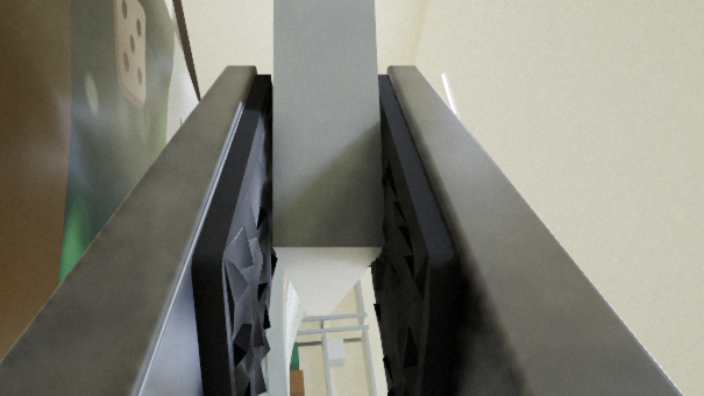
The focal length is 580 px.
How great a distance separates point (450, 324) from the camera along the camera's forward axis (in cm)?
3.8

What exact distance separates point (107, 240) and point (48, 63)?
0.094 metres

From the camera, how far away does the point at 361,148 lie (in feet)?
0.198

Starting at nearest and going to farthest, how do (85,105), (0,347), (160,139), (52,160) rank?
(0,347)
(52,160)
(85,105)
(160,139)

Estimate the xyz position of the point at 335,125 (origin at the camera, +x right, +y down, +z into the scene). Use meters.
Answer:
(-0.002, -0.008, 0.061)

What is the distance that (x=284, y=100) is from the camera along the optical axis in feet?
0.200

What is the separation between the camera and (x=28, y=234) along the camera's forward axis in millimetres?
100

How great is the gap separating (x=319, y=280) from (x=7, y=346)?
0.051 meters

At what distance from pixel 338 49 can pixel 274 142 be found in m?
0.013

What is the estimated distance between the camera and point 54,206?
0.112 m

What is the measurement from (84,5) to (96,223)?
0.056m

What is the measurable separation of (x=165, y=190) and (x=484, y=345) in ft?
0.082

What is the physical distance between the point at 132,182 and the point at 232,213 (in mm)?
145

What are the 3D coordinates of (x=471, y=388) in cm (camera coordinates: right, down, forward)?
(0.7, 1.1, 3.5)

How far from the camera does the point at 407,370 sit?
4.4 cm

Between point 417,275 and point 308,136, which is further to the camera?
point 308,136

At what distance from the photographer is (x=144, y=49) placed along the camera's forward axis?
209mm

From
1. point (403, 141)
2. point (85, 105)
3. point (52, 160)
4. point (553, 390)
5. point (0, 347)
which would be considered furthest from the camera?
point (85, 105)

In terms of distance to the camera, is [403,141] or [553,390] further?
[403,141]

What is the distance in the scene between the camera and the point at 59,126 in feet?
0.383

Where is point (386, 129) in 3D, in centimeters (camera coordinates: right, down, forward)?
(0.4, -0.7, 5.9)

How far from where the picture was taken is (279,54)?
62 millimetres

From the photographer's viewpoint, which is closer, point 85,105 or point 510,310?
point 510,310
